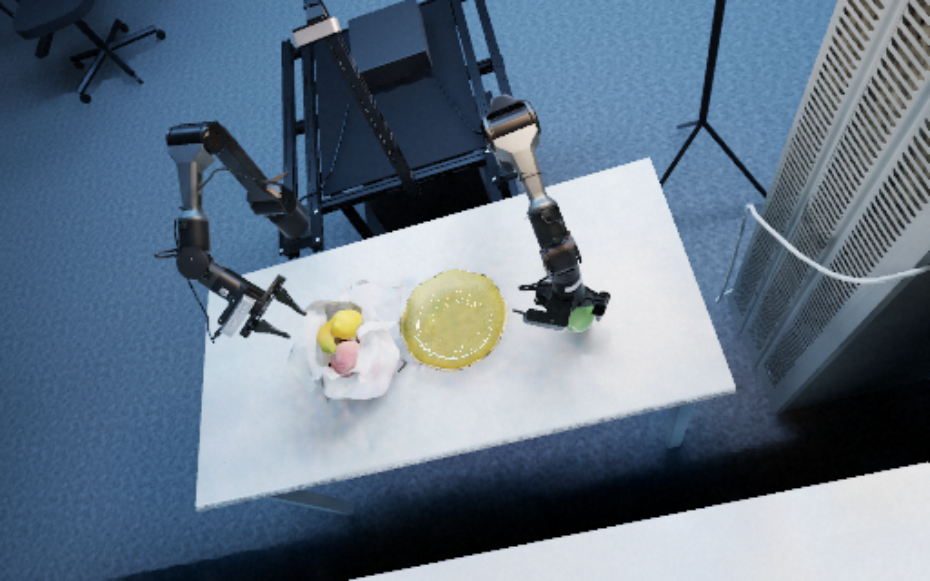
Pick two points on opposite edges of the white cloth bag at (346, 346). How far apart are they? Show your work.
Real size ≈ 26.4 cm
Edge pixels: (314, 301), (380, 395)
Apparent size = sqrt((380 - 314)^2 + (395 - 301)^2) = 115 px
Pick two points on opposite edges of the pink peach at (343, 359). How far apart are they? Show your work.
Real size ≈ 7.4 cm
Edge pixels: (341, 377), (346, 341)
Apparent size = sqrt((346 - 341)^2 + (377 - 341)^2) = 36 px
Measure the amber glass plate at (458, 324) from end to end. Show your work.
Real size ≈ 24.5 cm
Edge pixels: (405, 344), (501, 296)
Apparent size = sqrt((501 - 405)^2 + (344 - 296)^2) = 107 px
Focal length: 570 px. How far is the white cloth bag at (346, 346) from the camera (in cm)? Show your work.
Depth = focal length * real size / apparent size = 570 * 26.4 / 115 = 130.9 cm
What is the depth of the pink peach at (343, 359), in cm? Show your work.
Depth = focal length * real size / apparent size = 570 * 7.4 / 36 = 117.2 cm
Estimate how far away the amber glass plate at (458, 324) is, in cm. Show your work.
Depth = focal length * real size / apparent size = 570 * 24.5 / 107 = 130.5 cm
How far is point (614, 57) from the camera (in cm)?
253.3
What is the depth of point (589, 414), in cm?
115.5
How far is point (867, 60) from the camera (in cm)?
85.2
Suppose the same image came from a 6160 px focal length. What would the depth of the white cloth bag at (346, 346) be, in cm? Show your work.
Depth = focal length * real size / apparent size = 6160 * 26.4 / 115 = 1414.1 cm
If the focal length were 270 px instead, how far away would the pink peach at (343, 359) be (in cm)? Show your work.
Depth = focal length * real size / apparent size = 270 * 7.4 / 36 = 55.5 cm
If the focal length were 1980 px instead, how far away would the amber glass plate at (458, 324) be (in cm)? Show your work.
Depth = focal length * real size / apparent size = 1980 * 24.5 / 107 = 453.4 cm
